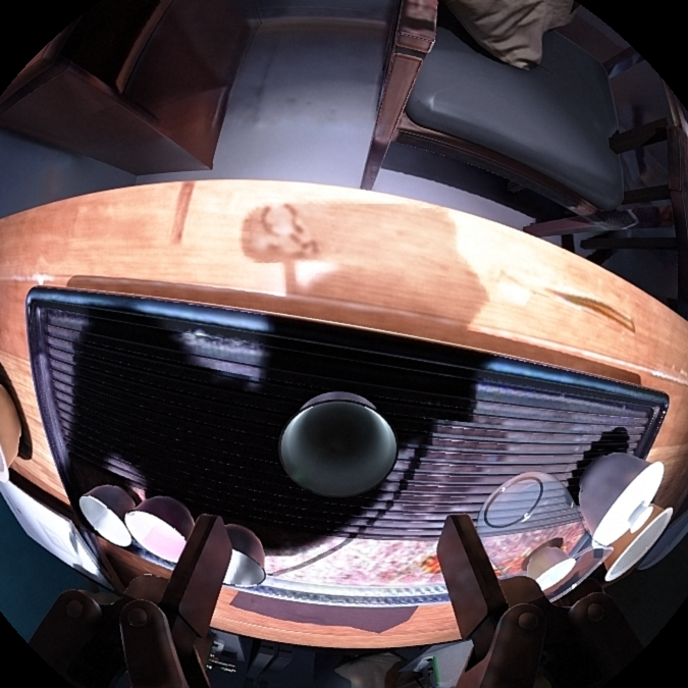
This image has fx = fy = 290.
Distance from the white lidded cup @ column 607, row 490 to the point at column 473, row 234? 22.1 centimeters
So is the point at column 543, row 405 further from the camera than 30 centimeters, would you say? no
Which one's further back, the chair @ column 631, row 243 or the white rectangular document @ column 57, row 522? the chair
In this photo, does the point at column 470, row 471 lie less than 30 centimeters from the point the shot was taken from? yes
